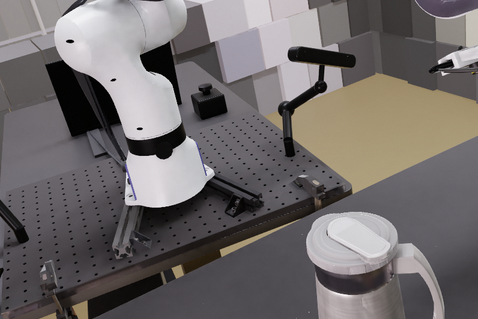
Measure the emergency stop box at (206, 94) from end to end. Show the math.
Actual size ≈ 9.6 cm
Edge pixels: (203, 83), (213, 116)
Size in pixels = √((213 − 203)² + (116 − 83)²) = 34 px
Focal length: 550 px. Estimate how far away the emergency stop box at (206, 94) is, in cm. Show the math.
Distance from the camera = focal length × actual size / size in pixels = 550 × 9.6 / 34 = 155.3 cm
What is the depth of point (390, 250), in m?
0.500
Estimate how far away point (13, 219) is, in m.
1.080
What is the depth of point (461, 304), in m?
0.745
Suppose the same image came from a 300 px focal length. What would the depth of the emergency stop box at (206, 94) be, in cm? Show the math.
Distance from the camera = focal length × actual size / size in pixels = 300 × 9.6 / 34 = 84.7 cm
